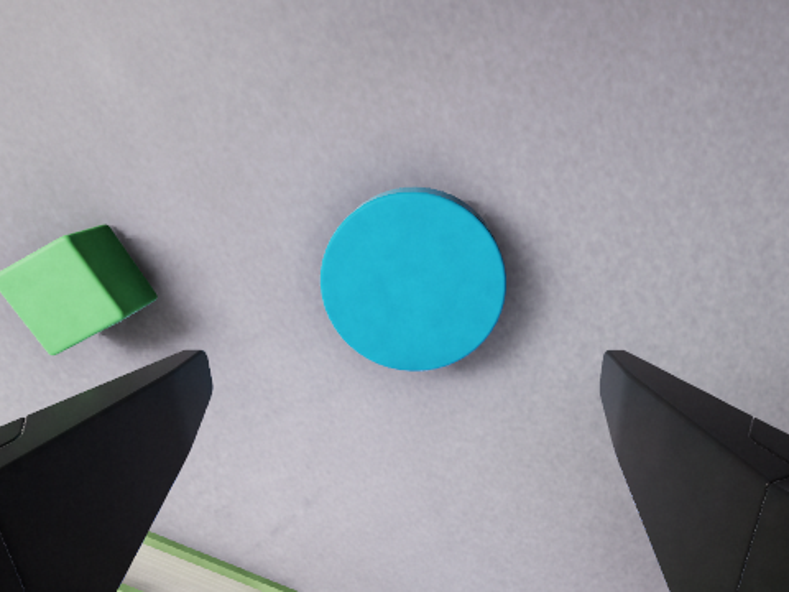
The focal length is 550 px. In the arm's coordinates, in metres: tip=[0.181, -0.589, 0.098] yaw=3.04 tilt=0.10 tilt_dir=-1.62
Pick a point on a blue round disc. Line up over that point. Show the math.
Blue round disc: pixel (411, 316)
Going straight down, the gripper lands at: (417, 307)
Offset right in the picture ~ -0.002 m
Offset up in the picture ~ -0.003 m
Picture right, in the arm's axes = (cos(yaw), sin(yaw)) = (cos(3.04), sin(3.04)) = (-0.995, 0.101)
Picture up, in the arm's axes = (-sin(yaw), cos(yaw)) = (-0.101, -0.995)
Move = offset right * picture right + offset up * picture up = -0.002 * (-0.995, 0.101) + (-0.003) * (-0.101, -0.995) = (0.002, 0.003) m
Target = tip + move = (0.181, -0.589) + (0.002, 0.003) = (0.183, -0.586) m
Length of the move = sqrt(0.002**2 + 0.003**2) = 0.004 m
Lined up before moving (within 0.02 m)? 0.004 < 0.02, so yes
